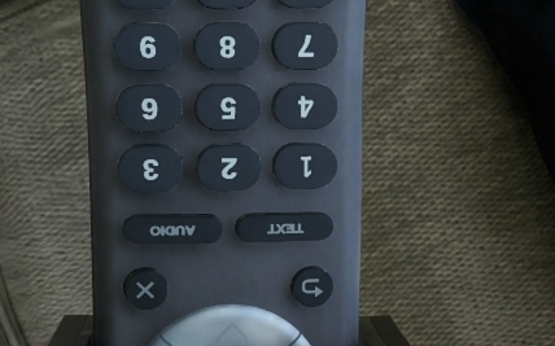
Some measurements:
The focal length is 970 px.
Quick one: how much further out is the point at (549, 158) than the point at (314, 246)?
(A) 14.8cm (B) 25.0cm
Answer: (B)
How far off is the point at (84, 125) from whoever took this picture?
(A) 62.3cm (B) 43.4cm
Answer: (B)
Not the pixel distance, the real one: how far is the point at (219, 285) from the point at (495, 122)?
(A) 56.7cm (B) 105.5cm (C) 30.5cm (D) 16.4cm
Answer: (C)
